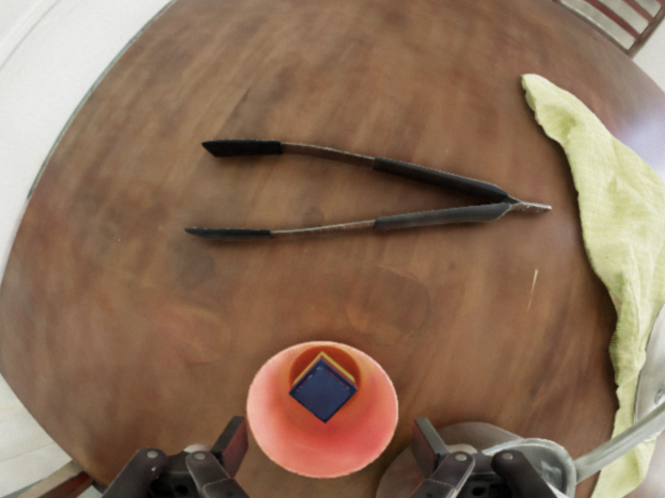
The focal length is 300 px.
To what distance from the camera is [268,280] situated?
0.762 ft

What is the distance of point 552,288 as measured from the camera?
0.757 feet

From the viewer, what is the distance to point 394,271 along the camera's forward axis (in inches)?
9.22

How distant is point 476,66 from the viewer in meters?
0.283

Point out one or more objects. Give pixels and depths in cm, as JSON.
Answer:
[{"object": "green towel", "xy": [644, 260], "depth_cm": 20.6}, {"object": "block", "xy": [325, 390], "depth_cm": 17.3}]

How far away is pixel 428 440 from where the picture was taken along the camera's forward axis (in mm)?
108

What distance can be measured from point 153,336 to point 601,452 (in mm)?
379

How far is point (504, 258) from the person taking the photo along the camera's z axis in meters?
0.236

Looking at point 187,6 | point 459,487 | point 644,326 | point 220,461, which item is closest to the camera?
point 459,487

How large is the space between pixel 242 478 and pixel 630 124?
683mm

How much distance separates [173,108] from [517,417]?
1.504 ft

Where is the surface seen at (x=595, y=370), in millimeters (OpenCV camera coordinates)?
(275, 128, 212)

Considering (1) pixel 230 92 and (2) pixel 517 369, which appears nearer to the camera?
(2) pixel 517 369

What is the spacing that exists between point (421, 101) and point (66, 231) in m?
0.403

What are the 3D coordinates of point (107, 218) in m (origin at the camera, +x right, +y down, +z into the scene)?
(-0.226, -0.031, 0.243)

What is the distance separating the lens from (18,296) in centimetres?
22.3

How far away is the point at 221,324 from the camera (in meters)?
0.225

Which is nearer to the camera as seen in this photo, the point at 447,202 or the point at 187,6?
the point at 447,202
